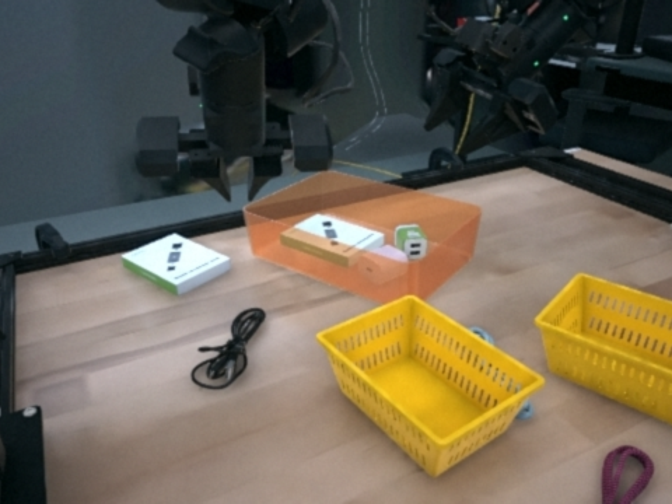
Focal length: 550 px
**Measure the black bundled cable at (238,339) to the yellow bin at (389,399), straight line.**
approx 200 mm

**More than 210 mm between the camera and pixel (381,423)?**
Yes.

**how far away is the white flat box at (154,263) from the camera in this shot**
Approximately 674 mm.

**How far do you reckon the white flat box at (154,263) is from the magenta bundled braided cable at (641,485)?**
Roughly 542 mm in a straight line.

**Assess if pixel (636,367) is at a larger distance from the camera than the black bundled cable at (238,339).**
No.

